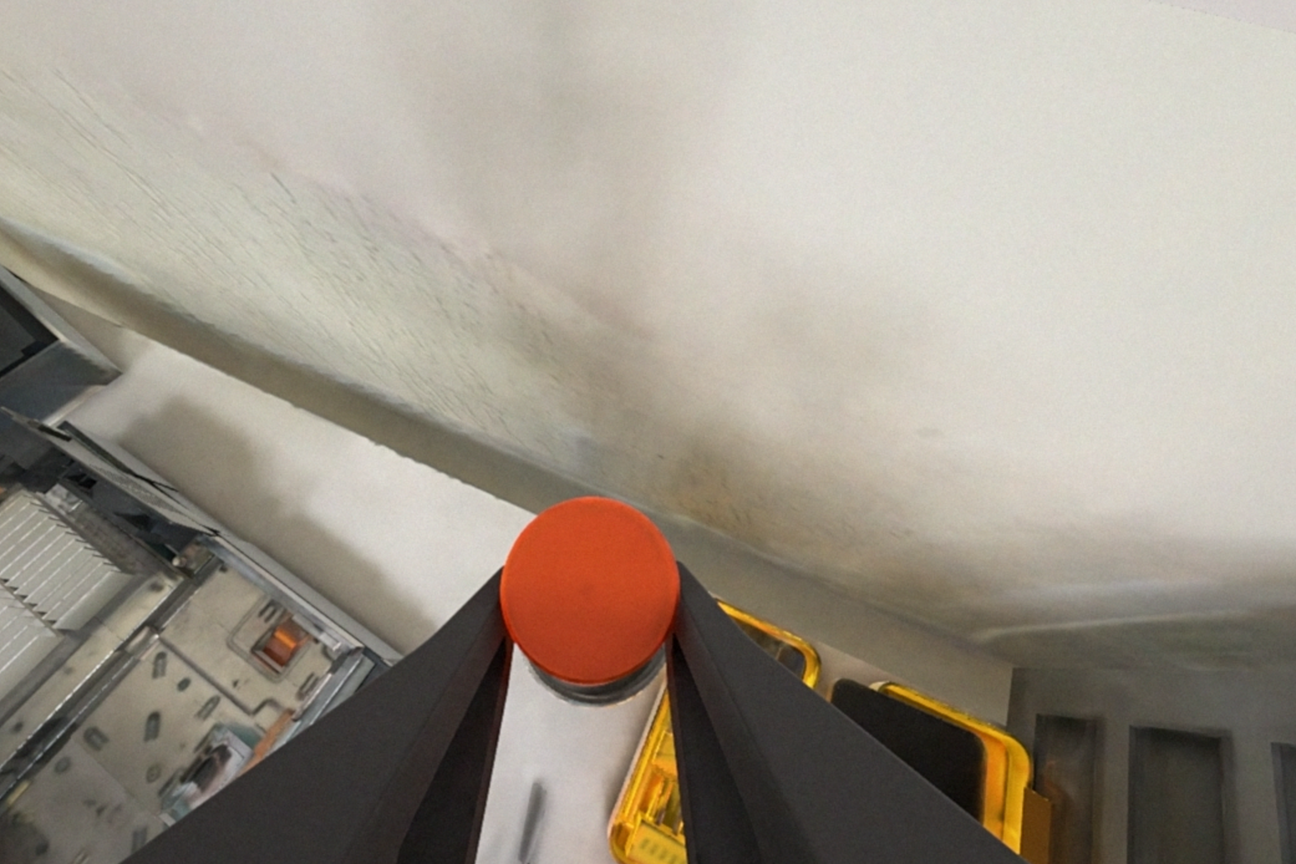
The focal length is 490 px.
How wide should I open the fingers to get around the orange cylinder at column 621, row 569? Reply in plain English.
Around 33 millimetres, I'd say.
